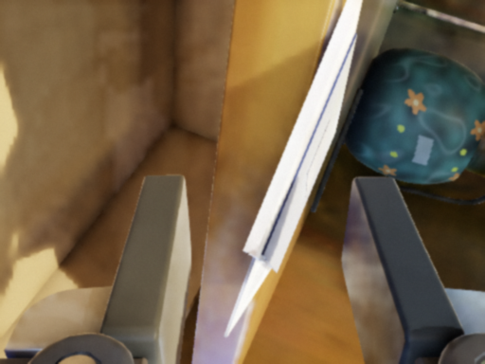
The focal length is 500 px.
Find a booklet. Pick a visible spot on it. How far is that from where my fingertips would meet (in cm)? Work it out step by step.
Where the fingertips would meet: at (268, 217), depth ≈ 9.6 cm
Booklet: at (299, 163), depth ≈ 10.0 cm
Forward = object depth - fingertip depth = 10.0 - 9.6 = 0.4 cm
Right of the fingertips ≈ 0.6 cm
Down from the fingertips ≈ -1.1 cm
Total distance = √(forward² + right² + down²) = √(0.4² + 0.6² + (-1.1)²) = 1.3 cm
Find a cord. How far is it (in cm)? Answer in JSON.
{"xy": [404, 189], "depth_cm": 39.8}
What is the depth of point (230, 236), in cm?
14.9
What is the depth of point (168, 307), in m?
0.07
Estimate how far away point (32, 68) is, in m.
0.22
